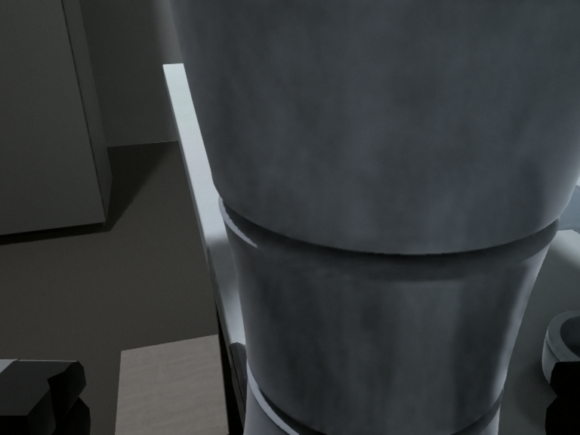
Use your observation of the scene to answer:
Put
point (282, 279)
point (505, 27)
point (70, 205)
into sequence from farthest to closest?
point (70, 205) → point (282, 279) → point (505, 27)

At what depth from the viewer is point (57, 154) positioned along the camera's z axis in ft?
5.82

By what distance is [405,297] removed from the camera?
6.7 cm

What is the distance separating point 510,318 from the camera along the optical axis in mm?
77

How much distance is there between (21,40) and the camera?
1.60 metres

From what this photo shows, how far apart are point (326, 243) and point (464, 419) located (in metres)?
0.04

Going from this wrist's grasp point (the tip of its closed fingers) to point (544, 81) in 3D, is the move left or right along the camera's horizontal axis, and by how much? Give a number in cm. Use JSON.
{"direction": "right", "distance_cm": 2.1}

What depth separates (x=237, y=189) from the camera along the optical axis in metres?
0.07

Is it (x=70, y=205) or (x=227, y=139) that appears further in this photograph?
(x=70, y=205)

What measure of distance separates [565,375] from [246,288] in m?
0.05

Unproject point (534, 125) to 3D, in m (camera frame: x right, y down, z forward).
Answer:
(0.026, -0.010, 0.055)

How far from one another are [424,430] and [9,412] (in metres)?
0.06

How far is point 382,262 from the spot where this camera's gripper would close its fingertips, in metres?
0.04

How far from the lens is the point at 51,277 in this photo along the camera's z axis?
1.68 meters

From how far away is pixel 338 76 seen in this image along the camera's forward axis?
5.2cm

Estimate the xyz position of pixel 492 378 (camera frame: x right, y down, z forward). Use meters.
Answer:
(0.033, 0.026, 0.083)

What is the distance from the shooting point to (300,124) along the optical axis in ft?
0.19

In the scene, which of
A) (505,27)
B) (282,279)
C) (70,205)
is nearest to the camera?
(505,27)

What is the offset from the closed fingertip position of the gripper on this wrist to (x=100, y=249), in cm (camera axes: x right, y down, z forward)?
(-66.2, 8.2, 174.6)

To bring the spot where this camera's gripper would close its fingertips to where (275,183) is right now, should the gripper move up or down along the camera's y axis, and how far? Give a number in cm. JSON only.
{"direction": "up", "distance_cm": 3.4}

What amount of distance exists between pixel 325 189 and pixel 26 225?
2016mm

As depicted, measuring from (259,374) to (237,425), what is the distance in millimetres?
1078

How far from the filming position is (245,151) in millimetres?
64

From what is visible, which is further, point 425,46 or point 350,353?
point 350,353

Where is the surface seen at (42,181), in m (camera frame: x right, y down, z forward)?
(-0.840, -0.122, 1.800)
